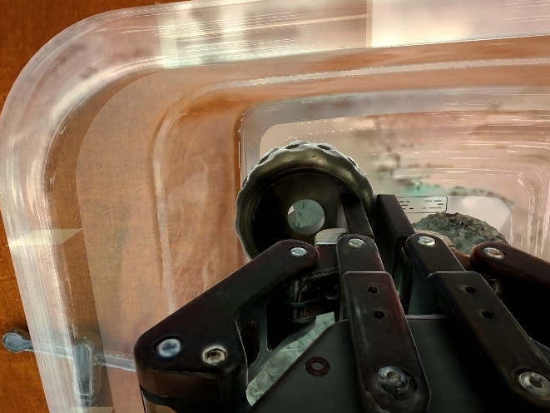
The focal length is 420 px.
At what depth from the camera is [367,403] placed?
0.073 meters

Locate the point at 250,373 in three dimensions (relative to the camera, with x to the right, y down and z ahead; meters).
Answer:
(-0.006, 0.043, 0.110)

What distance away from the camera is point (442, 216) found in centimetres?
20.6

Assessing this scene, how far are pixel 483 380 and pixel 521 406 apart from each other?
12mm

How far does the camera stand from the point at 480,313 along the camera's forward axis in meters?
0.090

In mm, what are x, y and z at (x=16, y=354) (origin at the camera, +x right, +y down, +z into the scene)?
(-181, 103, 301)

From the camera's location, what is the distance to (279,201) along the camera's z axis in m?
0.173

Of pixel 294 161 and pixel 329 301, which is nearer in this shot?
pixel 329 301

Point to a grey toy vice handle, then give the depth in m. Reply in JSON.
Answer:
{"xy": [16, 337], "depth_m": 0.288}

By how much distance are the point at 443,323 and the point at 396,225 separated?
4.9cm

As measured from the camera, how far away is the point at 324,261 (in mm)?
127

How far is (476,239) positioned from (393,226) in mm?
77

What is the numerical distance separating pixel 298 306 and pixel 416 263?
37 mm

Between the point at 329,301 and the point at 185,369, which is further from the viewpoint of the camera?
the point at 329,301

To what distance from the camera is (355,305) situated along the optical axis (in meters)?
0.093

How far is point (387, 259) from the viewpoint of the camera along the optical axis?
0.486 ft

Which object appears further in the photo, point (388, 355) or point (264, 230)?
point (264, 230)

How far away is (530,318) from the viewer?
11.9cm
